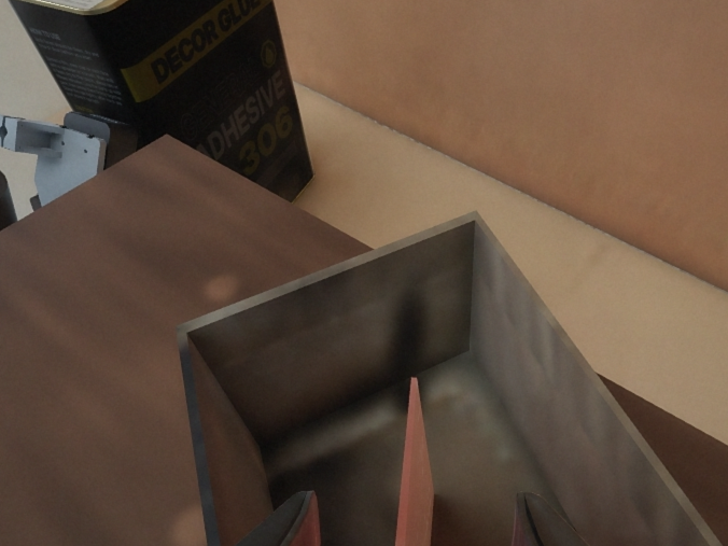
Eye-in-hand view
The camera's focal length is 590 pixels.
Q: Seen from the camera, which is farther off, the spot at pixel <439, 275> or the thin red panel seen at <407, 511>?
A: The spot at pixel <439, 275>
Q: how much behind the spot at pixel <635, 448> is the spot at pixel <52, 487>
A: 0.092 m
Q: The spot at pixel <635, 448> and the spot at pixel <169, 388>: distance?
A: 0.170 m
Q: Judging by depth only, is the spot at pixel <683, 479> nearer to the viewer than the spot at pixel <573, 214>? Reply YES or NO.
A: YES
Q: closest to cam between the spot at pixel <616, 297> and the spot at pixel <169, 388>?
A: The spot at pixel <169, 388>
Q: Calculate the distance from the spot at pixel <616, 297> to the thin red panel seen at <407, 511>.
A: 0.462 m
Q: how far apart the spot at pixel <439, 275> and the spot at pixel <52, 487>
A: 0.149 m
